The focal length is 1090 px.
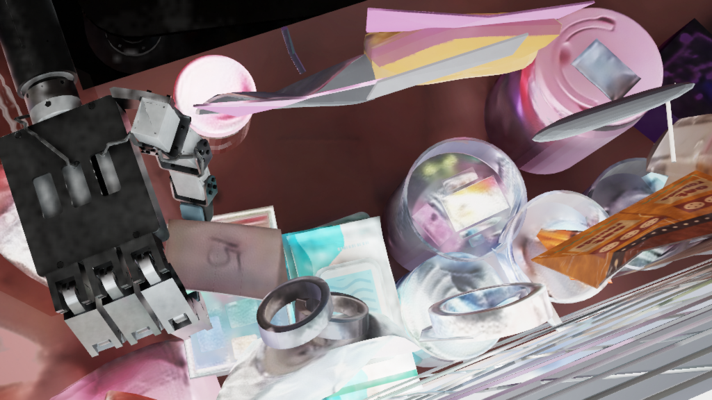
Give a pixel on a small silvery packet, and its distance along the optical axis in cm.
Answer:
[596,57], 104.4 cm

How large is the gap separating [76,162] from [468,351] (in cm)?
41.0

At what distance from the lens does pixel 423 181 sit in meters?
1.086

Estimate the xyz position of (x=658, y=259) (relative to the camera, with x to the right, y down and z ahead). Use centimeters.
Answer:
(30.7, 6.0, 110.4)

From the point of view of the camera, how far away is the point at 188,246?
958 millimetres

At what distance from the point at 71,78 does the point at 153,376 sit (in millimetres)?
305

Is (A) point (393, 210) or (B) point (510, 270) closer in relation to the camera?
(B) point (510, 270)

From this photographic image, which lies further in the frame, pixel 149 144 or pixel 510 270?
pixel 510 270

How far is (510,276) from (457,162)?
0.438 ft

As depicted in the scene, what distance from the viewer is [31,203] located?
33.49 inches

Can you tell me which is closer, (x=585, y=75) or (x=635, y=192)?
(x=585, y=75)

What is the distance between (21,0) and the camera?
0.886 meters

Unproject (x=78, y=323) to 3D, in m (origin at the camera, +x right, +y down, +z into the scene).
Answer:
(-0.215, 0.096, 0.845)

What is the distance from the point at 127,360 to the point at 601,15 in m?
0.570

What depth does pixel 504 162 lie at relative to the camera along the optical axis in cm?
106.9

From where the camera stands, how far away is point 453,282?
3.418ft

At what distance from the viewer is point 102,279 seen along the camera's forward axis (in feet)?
2.720

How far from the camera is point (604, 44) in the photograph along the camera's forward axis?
1.056 meters
